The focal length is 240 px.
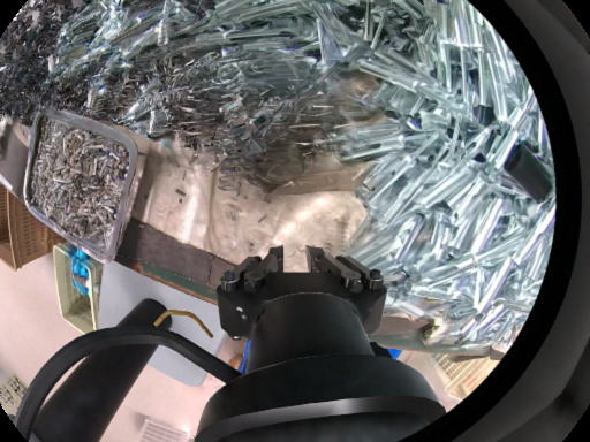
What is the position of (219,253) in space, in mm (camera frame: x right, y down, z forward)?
(-90, 39, 275)

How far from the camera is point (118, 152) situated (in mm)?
228

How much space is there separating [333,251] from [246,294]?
185 millimetres

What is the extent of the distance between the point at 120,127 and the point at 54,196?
0.157 meters

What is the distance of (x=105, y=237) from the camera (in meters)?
0.258

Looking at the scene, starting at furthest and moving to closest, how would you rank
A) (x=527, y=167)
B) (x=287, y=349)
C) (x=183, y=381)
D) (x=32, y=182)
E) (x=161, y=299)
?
(x=183, y=381)
(x=161, y=299)
(x=32, y=182)
(x=527, y=167)
(x=287, y=349)

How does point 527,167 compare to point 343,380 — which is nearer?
point 343,380

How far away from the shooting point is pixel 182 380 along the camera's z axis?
69.2cm

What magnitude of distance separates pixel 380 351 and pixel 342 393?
3.9 centimetres

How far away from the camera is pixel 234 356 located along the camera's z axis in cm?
93.3

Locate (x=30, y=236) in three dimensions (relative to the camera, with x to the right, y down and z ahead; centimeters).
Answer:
(-107.8, 6.3, 54.1)

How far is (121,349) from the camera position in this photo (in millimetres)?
395

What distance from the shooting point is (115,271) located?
0.598 meters

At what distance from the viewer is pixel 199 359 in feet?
0.182

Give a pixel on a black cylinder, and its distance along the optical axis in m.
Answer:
(522,158), 0.141 m

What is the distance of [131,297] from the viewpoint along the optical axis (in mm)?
617

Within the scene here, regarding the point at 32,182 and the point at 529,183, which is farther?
the point at 32,182

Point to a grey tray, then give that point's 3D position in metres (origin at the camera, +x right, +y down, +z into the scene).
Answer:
(108, 251), at (-0.245, 0.040, 0.248)

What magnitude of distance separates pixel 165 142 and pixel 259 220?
0.154 metres
